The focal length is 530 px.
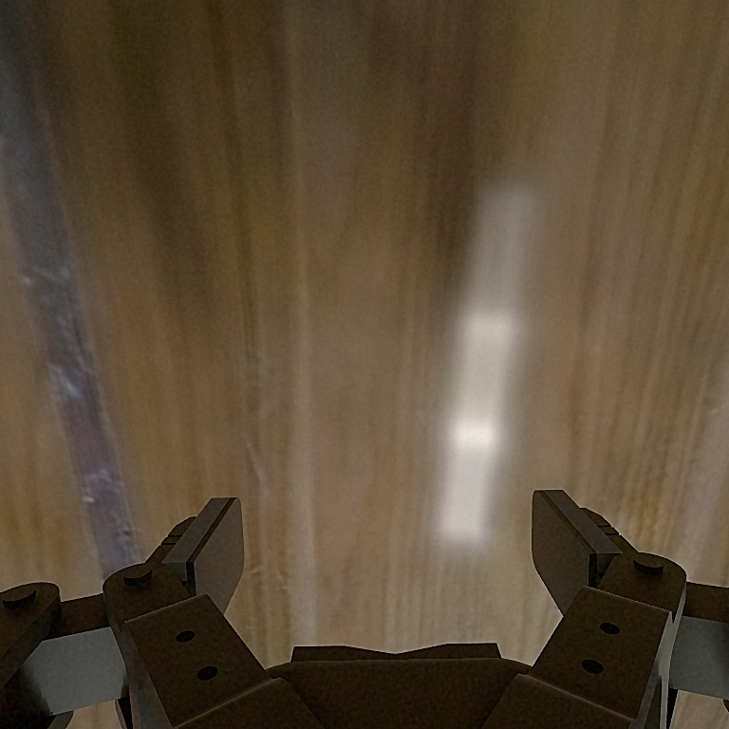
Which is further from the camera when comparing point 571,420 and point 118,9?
point 571,420

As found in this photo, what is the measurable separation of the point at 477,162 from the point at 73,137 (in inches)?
5.32

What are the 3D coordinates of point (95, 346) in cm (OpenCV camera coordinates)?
(-10.4, -0.7, 20.5)

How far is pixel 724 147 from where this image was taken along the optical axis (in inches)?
6.97

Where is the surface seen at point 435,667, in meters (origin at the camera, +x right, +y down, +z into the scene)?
(0.010, 0.043, 0.075)

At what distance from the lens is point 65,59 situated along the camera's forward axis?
0.168 m

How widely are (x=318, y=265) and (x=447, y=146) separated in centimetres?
6.0

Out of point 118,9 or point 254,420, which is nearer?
point 118,9

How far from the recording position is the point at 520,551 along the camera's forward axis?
242 mm

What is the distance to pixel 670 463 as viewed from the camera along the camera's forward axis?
0.224 m

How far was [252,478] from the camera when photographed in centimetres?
22.8

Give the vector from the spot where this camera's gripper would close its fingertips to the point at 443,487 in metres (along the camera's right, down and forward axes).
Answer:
(0.028, 0.009, 0.082)

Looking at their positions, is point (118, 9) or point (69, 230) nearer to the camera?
point (118, 9)

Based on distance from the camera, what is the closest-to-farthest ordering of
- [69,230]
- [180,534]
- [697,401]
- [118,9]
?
[180,534] < [118,9] < [69,230] < [697,401]

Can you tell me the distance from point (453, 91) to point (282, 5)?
59 millimetres

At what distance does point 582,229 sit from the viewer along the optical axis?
0.187m

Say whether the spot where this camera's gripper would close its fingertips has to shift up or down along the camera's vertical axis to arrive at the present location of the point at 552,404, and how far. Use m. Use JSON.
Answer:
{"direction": "up", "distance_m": 0.027}

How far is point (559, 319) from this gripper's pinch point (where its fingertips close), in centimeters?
10.5

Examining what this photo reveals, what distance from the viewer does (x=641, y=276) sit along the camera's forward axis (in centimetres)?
19.4

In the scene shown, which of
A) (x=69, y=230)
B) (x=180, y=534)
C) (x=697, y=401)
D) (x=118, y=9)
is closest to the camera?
(x=180, y=534)

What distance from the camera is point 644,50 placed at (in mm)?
167

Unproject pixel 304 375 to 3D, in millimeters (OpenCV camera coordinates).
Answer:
(-24, 4, 210)

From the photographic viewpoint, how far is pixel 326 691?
7.1cm

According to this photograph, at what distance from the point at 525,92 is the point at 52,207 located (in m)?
0.164

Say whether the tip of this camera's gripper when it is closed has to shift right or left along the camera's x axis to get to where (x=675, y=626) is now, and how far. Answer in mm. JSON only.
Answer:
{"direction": "right", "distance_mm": 43}

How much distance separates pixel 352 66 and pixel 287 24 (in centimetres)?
2.3

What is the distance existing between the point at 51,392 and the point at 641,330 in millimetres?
231
